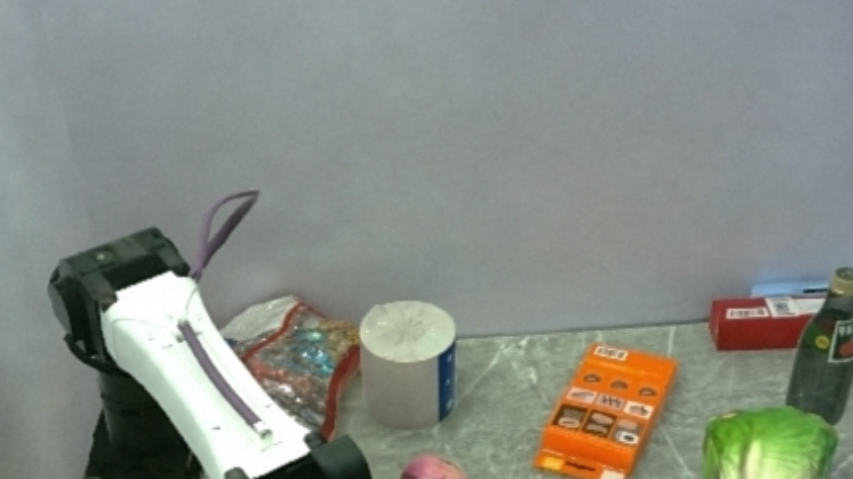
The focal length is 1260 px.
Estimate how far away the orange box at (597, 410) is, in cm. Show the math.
Real span ≈ 10.6 cm
Opposite edges: (563, 396), (653, 434)
Span in the image = √((653 - 563)² + (434 - 396)²) = 98 px
Distance = focal length · real span / span in the image = 1260 · 10.6 / 98 = 136.3 cm
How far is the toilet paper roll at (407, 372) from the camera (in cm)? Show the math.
Real span ≈ 14.5 cm
Opposite edges: (407, 301), (407, 431)
Span in the image = 431 - 301 = 130 px
Distance = focal length · real span / span in the image = 1260 · 14.5 / 130 = 140.5 cm
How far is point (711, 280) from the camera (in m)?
1.52
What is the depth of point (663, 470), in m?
1.35
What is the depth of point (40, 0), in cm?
123.9
